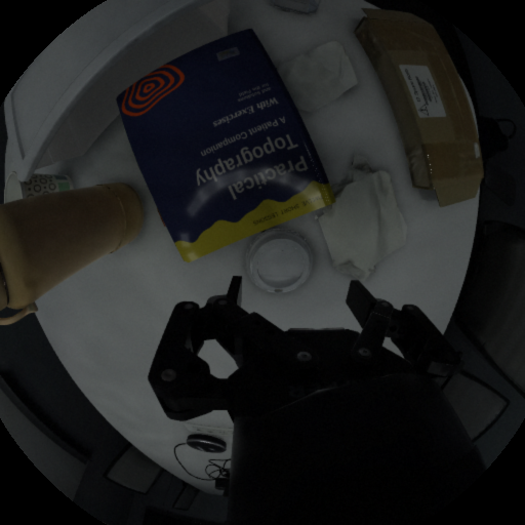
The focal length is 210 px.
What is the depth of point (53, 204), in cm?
11.1
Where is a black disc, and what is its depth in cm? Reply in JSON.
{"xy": [207, 443], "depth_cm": 47.2}
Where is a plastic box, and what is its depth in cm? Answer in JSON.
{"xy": [180, 41], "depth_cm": 12.9}
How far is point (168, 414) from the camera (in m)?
0.064
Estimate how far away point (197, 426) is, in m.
0.472
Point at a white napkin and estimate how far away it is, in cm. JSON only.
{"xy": [307, 89], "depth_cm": 19.8}
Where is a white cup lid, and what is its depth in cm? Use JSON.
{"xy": [268, 255], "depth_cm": 26.2}
